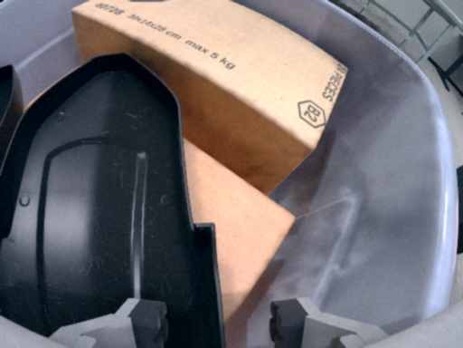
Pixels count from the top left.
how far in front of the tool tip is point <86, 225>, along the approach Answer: 4.4 cm.
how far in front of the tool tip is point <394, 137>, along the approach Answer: 8.8 cm.
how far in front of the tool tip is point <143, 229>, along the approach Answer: 4.7 cm.
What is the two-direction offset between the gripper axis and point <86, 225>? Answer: 8.4 cm to the left and 2.8 cm up to line up with point <86, 225>.
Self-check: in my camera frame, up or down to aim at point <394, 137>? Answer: Looks like up.
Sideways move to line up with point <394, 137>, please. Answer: 17.0 cm to the right or so.
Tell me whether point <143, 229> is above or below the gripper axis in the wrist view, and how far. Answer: Just 2.8 cm up.
